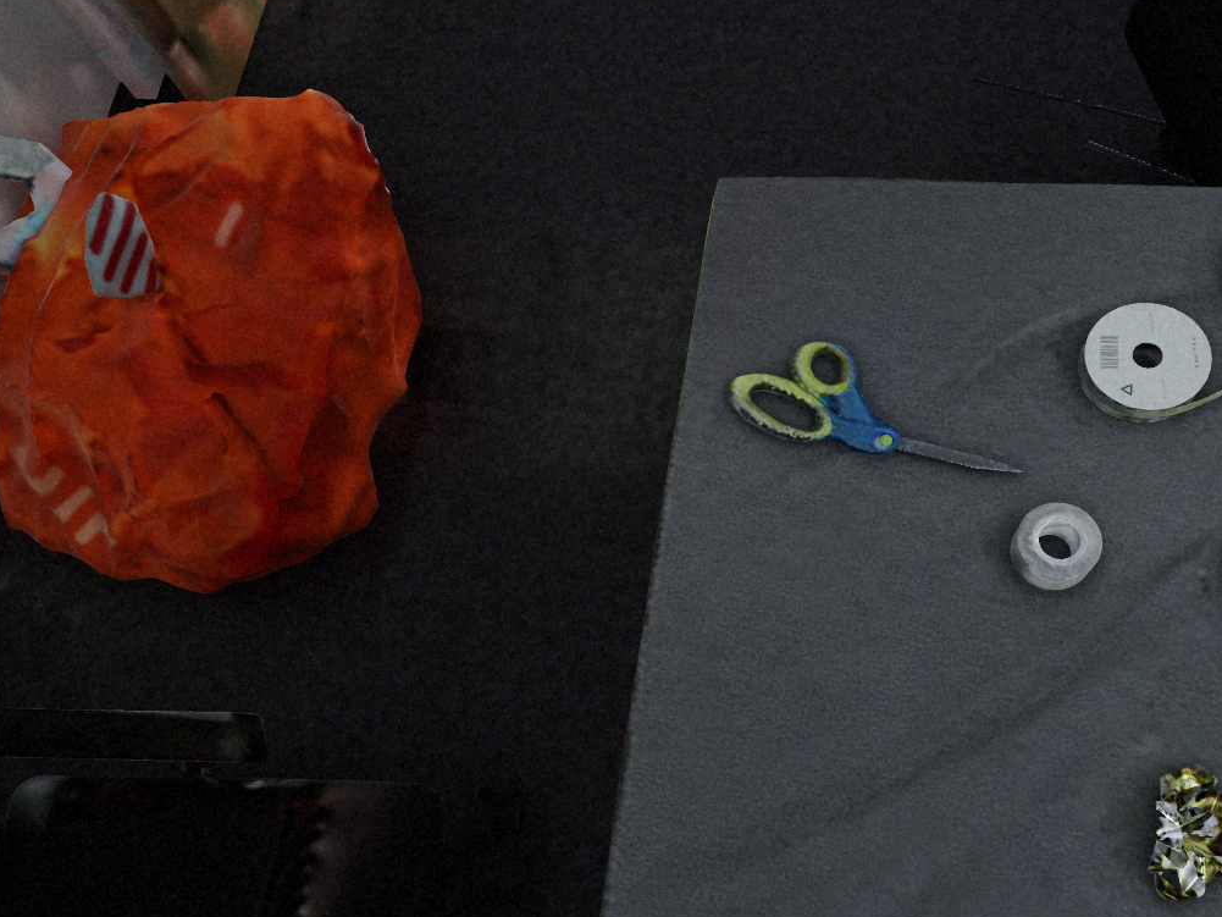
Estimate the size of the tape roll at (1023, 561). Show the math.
Real size ≈ 5.8 cm
Edge pixels: (1031, 583), (1080, 509)
Size in pixels = √((1080 - 1031)² + (583 - 509)²) = 89 px
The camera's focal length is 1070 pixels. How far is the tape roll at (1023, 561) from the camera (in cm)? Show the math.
Distance from the camera = focal length · real size / size in pixels = 1070 · 5.8 / 89 = 69.7 cm
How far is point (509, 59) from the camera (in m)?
1.876
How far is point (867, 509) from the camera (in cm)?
76.3
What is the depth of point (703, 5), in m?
1.842
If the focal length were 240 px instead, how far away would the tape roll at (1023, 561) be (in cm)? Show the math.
Distance from the camera = focal length · real size / size in pixels = 240 · 5.8 / 89 = 15.6 cm
